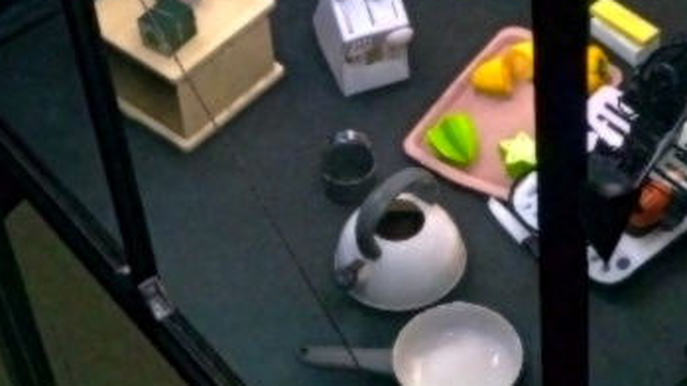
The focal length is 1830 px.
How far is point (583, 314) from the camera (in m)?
1.030
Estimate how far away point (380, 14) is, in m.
1.857
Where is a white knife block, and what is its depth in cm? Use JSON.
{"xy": [374, 18], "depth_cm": 185.5}
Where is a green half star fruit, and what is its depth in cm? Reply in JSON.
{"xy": [461, 138], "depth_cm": 183.5}
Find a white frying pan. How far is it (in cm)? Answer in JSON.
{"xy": [477, 361], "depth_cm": 168.2}
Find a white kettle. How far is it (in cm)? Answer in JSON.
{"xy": [374, 262], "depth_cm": 169.9}
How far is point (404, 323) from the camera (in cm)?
171.9
